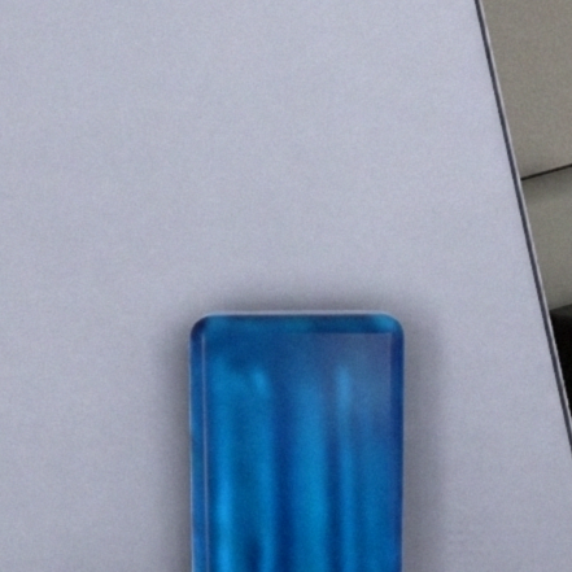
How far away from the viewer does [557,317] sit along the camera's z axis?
576mm

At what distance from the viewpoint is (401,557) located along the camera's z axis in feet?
0.223

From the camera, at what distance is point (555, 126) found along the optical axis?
805 millimetres

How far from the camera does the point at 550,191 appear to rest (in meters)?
0.617

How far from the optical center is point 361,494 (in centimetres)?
6.6
